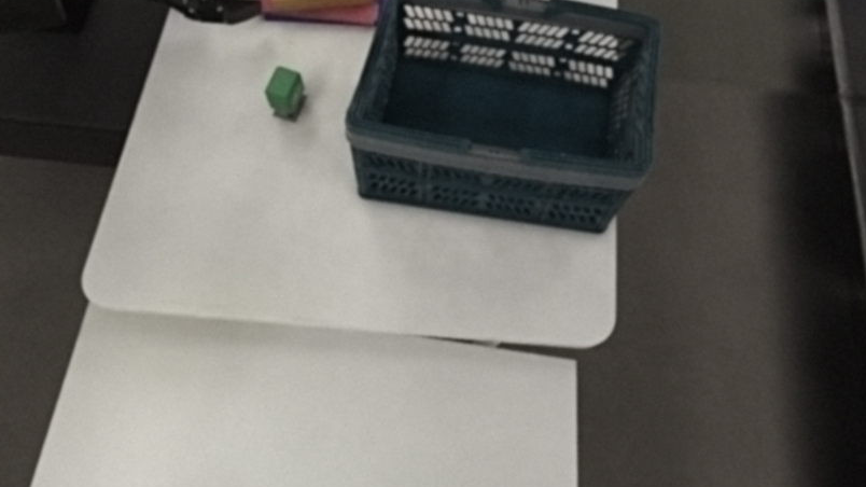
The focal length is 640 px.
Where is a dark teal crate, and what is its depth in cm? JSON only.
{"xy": [555, 142], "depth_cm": 81.4}
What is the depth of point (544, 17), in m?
0.71
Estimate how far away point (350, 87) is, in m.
0.85
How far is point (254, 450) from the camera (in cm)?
71.0
